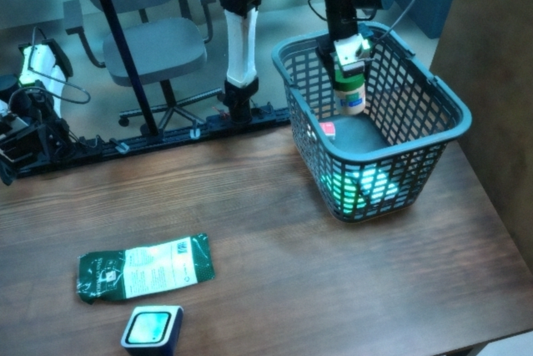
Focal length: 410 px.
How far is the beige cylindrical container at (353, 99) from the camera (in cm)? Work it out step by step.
Physical span ≈ 6.5 cm
Edges: (335, 103), (365, 97)
Span in the image = sqrt((365 - 335)^2 + (103 - 97)^2) = 31 px
Distance = focal length * physical span / span in the image = 410 * 6.5 / 31 = 86.0 cm
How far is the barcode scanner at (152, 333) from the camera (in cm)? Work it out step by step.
Physical span ≈ 10.2 cm
Edges: (126, 327), (177, 340)
Span in the image = sqrt((177 - 126)^2 + (340 - 327)^2) = 53 px
Distance = focal length * physical span / span in the image = 410 * 10.2 / 53 = 78.9 cm
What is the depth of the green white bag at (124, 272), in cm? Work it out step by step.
Physical span ≈ 29.9 cm
Edges: (75, 281), (211, 258)
Span in the image = sqrt((211 - 75)^2 + (281 - 258)^2) = 138 px
Distance = focal length * physical span / span in the image = 410 * 29.9 / 138 = 88.8 cm
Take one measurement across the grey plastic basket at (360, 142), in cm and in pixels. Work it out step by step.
Physical span ≈ 38.1 cm
Edges: (293, 140), (451, 90)
Span in the image = sqrt((451 - 293)^2 + (140 - 90)^2) = 166 px
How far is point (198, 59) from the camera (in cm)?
192.8
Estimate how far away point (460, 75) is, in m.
1.089
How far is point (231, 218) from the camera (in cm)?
102.1
